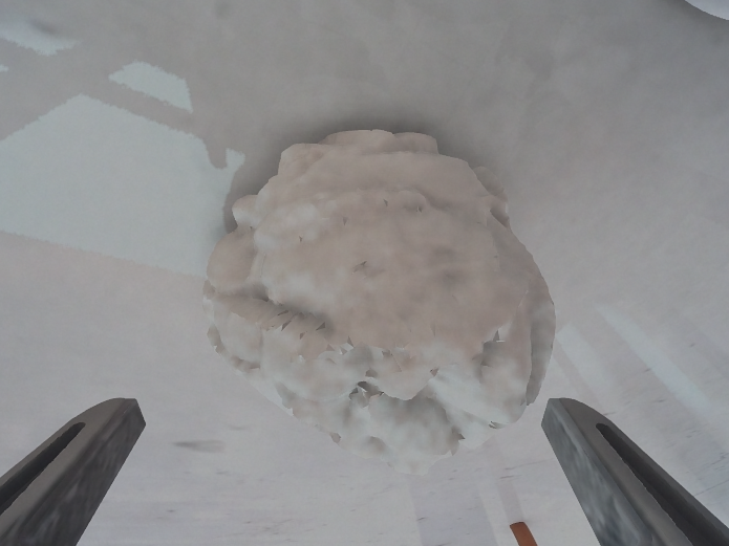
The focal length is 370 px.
Has the white crumpled trash at (x=352, y=259) got more than 4.6 centimetres of space between it and the camera? Yes or no? Answer: yes
nearer the camera? pixel (x=395, y=170) or pixel (x=263, y=161) Answer: pixel (x=395, y=170)
How much distance lies between the white crumpled trash at (x=352, y=259) and pixel (x=395, y=170), point to point (centimeters)? Answer: 3.4
Distance of pixel (x=590, y=190) from the lens (centimeters)? Answer: 15.5
which is deeper pixel (x=0, y=321) or pixel (x=194, y=70) Answer: pixel (x=0, y=321)
What is the depth value of pixel (x=413, y=81) (centimeters)? Answer: 11.7
If I'm looking through this camera, how far away is pixel (x=405, y=157) (centimeters)? Answer: 9.6
Taking depth into account, what's the distance between pixel (x=194, y=70) and pixel (x=413, y=81) (centimeters)? Answer: 6.6
